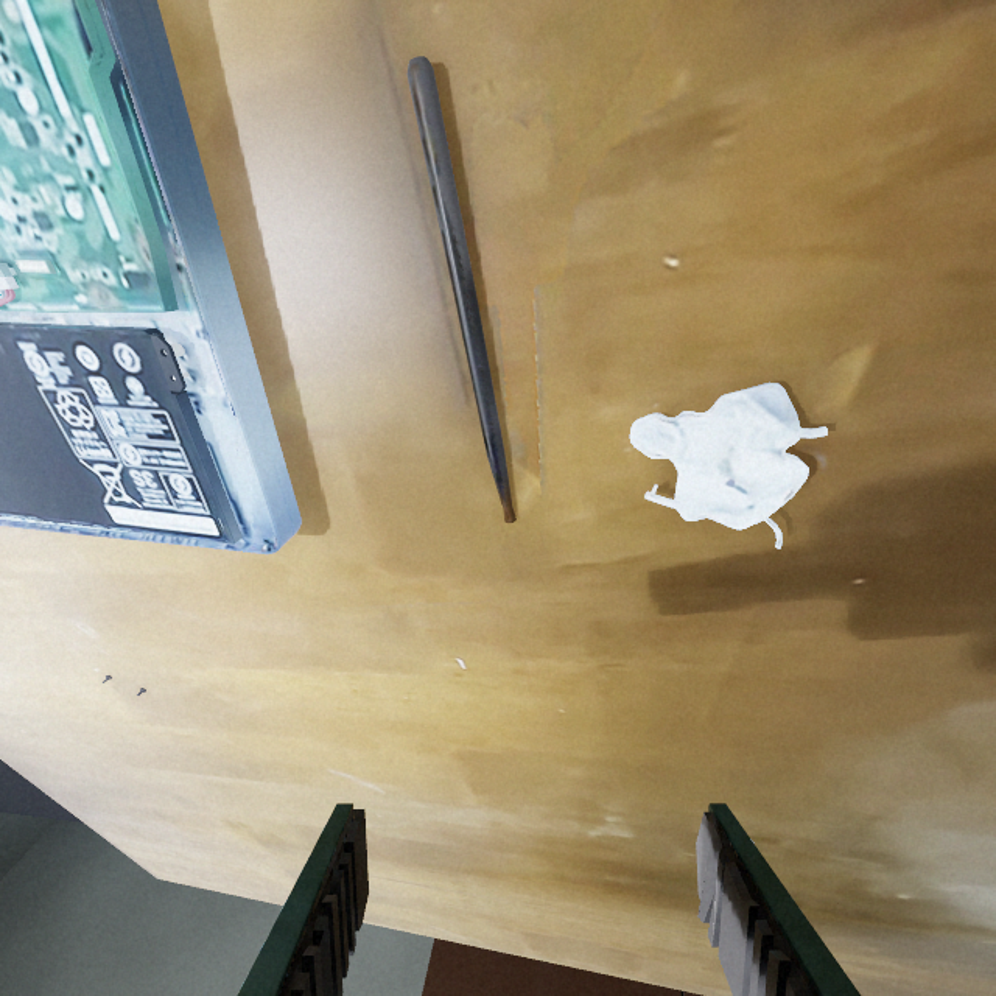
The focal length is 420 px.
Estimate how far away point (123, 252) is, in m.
0.13
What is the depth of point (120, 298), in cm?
13.5
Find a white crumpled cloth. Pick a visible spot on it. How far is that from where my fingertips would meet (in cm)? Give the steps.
Where the fingertips would meet: at (531, 849), depth ≈ 10.2 cm
White crumpled cloth: at (747, 480), depth ≈ 14.0 cm
Ahead = object depth − fingertip depth = 14.0 − 10.2 = 3.8 cm
Right of the fingertips ≈ 7.5 cm
Down from the fingertips ≈ -9.2 cm
Total distance = √(ahead² + right² + down²) = √(3.8² + 7.5² + (-9.2)²) = 12.5 cm
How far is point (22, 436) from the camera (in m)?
0.17
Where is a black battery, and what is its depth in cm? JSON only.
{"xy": [73, 427], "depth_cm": 16.7}
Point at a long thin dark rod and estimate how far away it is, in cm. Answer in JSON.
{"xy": [459, 271], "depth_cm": 12.8}
